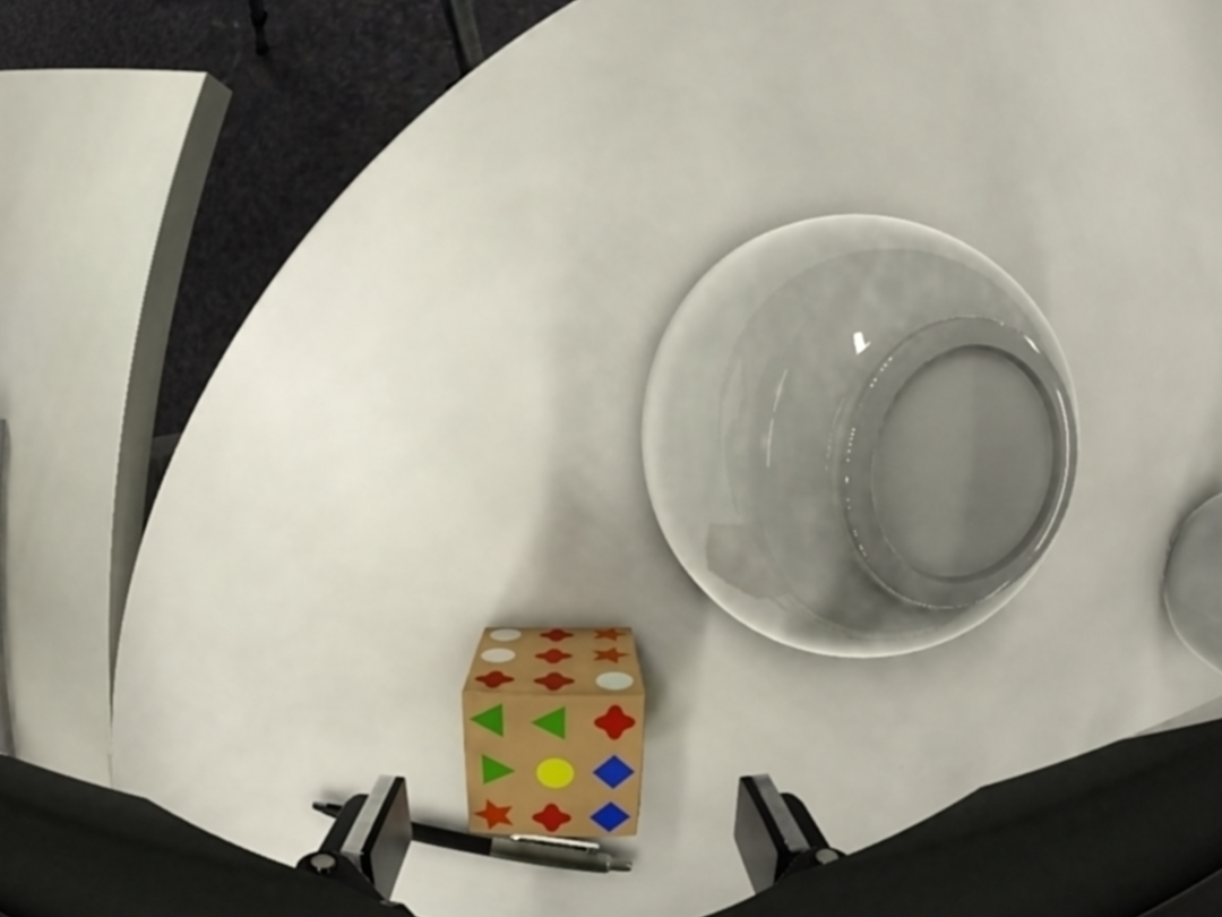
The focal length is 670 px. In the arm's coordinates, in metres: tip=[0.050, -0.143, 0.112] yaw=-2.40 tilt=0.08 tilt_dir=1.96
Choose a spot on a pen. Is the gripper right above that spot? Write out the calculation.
Pen: at (449, 841)
Where the gripper would land: (572, 761)
Offset right in the picture ≈ -0.050 m
Offset up in the picture ≈ -0.074 m
Picture right, in the arm's axes = (cos(yaw), sin(yaw)) = (cos(-2.40), sin(-2.40)) = (-0.737, -0.675)
Picture up, in the arm's axes = (-sin(yaw), cos(yaw)) = (0.675, -0.737)
Move = offset right × picture right + offset up × picture up = -0.050 × (-0.737, -0.675) + (-0.074) × (0.675, -0.737) = (-0.013, 0.088) m
New position = tip + move = (0.050, -0.143) + (-0.013, 0.088) = (0.037, -0.055) m
Length of the move = √((-0.013)² + 0.088²) = 0.089 m
Lined up (within 0.02 m)? 0.089 ≥ 0.02, so no
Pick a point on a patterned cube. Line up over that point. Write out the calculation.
Patterned cube: at (571, 769)
Where the gripper would land: (572, 761)
Offset right in the picture ≈ 0.000 m
Offset up in the picture ≈ -0.003 m
Picture right, in the arm's axes = (cos(yaw), sin(yaw)) = (cos(-2.40), sin(-2.40)) = (-0.737, -0.675)
Picture up, in the arm's axes = (-sin(yaw), cos(yaw)) = (0.675, -0.737)
Move = offset right × picture right + offset up × picture up = 0.000 × (-0.737, -0.675) + (-0.003) × (0.675, -0.737) = (-0.002, 0.002) m
New position = tip + move = (0.050, -0.143) + (-0.002, 0.002) = (0.048, -0.141) m
Length of the move = √((-0.002)² + 0.002²) = 0.003 m
Lined up already (within 0.02 m)? 0.003 < 0.02, so yes
